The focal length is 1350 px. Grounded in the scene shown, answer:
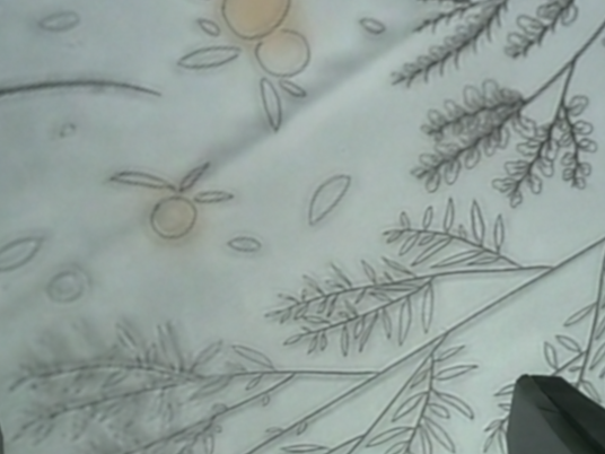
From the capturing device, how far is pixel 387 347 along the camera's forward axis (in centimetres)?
26.8

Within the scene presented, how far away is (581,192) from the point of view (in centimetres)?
26.4

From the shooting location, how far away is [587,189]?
0.868 feet

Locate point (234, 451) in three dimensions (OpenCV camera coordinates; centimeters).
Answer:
(-1.4, 4.5, 27.0)

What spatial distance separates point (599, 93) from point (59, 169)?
10.4cm

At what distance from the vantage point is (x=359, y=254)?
0.262m

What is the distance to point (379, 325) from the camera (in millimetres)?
267

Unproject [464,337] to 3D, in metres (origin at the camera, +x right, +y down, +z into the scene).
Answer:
(0.032, 0.022, 0.270)

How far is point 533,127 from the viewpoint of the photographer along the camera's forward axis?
0.260 meters

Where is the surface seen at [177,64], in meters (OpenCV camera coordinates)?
(-0.023, -0.030, 0.248)

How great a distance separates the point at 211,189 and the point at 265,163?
11 millimetres

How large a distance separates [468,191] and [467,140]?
1.0 cm

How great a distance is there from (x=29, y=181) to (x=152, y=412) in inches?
2.03

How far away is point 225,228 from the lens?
0.257 m

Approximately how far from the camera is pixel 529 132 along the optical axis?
26.0cm

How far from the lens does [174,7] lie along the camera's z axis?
24.5 centimetres

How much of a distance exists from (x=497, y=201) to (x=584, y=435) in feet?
0.474
